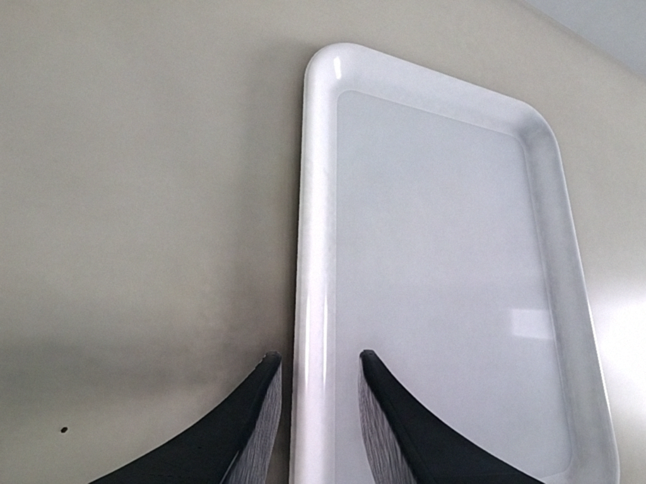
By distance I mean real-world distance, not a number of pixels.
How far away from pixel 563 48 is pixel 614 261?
207 millimetres

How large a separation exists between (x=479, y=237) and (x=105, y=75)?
0.215 metres

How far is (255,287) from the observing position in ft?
0.404

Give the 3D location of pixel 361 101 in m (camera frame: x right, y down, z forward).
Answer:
(0.023, -0.084, 0.162)

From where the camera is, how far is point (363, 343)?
131 millimetres

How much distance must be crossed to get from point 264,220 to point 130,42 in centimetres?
10.5

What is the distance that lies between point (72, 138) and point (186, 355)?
0.101m

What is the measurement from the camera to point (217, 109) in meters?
0.135

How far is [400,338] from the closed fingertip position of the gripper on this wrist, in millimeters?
54

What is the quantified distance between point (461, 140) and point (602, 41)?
0.259 metres

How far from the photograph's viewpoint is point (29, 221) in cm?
10.2

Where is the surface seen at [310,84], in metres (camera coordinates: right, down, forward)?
(-0.007, -0.081, 0.139)

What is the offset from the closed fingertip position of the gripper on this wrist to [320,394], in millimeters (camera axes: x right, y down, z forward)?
(0, 16, 15)

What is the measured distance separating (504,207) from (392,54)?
12.9 cm

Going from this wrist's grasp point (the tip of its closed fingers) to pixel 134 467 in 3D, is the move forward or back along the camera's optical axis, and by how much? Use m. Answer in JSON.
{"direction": "back", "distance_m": 0.056}

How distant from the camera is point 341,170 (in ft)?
0.483

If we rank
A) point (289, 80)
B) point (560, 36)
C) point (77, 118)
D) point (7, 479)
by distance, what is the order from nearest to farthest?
point (7, 479)
point (77, 118)
point (289, 80)
point (560, 36)

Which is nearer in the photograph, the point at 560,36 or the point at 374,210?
the point at 374,210

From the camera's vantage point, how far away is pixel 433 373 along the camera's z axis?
14.0 cm

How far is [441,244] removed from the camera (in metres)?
0.159

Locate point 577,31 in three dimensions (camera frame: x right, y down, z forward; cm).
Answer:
(25.8, -21.4, 27.4)

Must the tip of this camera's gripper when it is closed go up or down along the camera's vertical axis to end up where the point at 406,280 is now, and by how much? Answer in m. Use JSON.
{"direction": "up", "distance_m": 0.029}

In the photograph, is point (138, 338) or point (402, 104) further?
point (402, 104)

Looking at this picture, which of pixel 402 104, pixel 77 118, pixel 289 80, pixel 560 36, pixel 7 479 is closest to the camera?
pixel 7 479

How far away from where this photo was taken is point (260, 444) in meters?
0.071

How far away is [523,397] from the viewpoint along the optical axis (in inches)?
6.14

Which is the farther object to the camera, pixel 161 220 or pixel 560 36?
pixel 560 36
